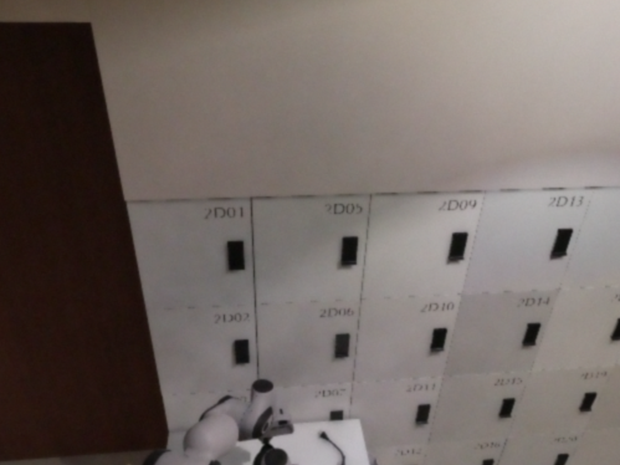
From this vantage point, how far off is the locker door located at column 434, row 248? (Unit: m) Answer: 1.81
How far off is pixel column 534, row 188 from whoever took this picture? (Unit: m) Answer: 1.70
Does pixel column 465, row 327 fall at a range of less than 3 metres from the camera? Yes or no? Answer: Yes.
how far away is pixel column 400, row 107 from the camera in this shot
(Unit: m) Answer: 1.50
Determine the distance from pixel column 234, row 317 to pixel column 400, row 107. (Unit: m) Answer: 0.93
Checking: how far is pixel column 193, row 267 from my camera right now? (Unit: m) Answer: 1.74
How much is the distance from pixel column 470, row 260 to the locker door located at column 434, row 248? (Unit: m) Answer: 0.15
